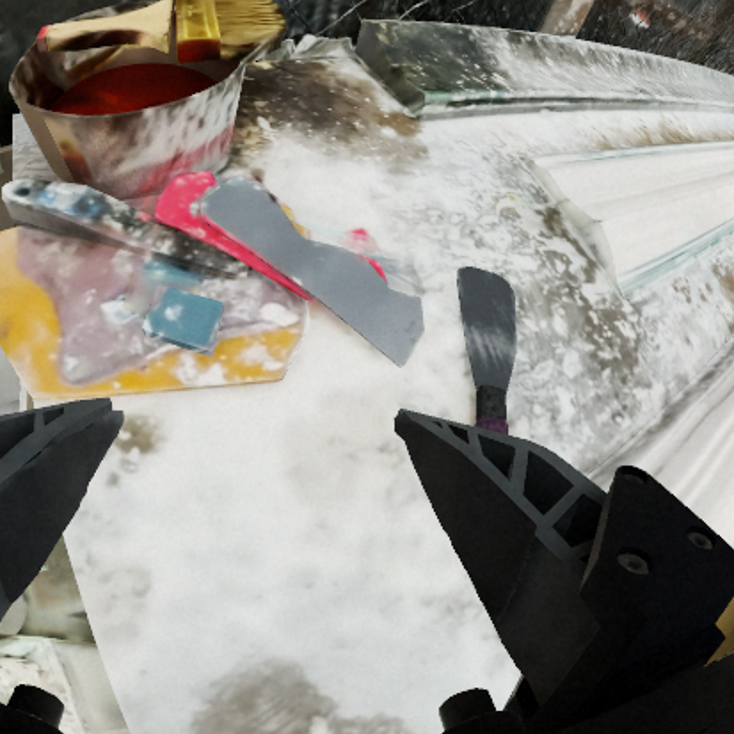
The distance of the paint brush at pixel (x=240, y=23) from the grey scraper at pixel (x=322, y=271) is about 0.18 m.
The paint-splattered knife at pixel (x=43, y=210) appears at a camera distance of 0.22 m.
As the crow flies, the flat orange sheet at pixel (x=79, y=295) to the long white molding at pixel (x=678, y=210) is 0.56 m.
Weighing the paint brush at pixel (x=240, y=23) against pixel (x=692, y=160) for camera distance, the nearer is the paint brush at pixel (x=240, y=23).
